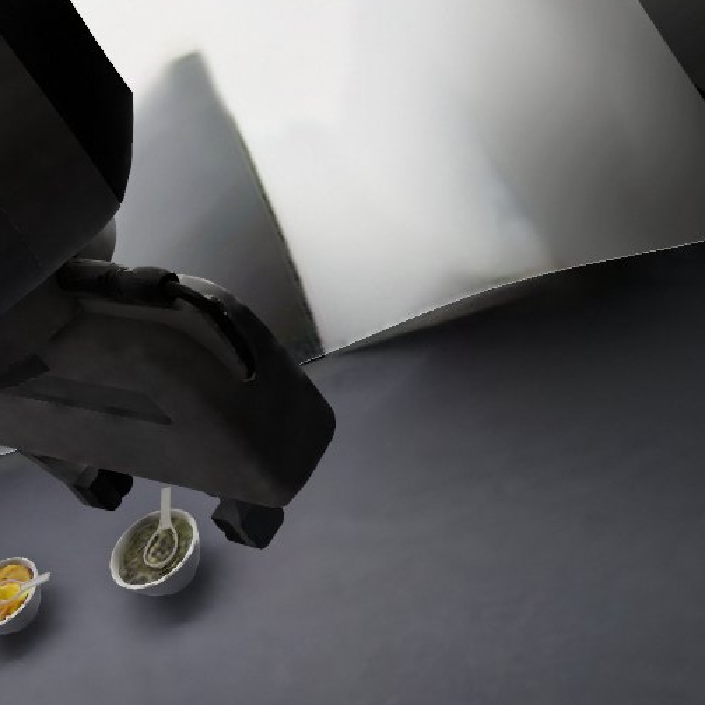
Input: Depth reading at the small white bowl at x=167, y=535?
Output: 75.2 centimetres
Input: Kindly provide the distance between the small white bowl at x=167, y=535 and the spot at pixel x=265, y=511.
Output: 15.2 centimetres
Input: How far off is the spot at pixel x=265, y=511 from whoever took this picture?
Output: 61.0 centimetres
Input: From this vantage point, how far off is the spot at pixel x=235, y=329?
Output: 51.0 centimetres
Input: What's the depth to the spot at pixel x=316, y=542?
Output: 73.7 centimetres
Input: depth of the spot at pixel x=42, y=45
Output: 41.2 centimetres
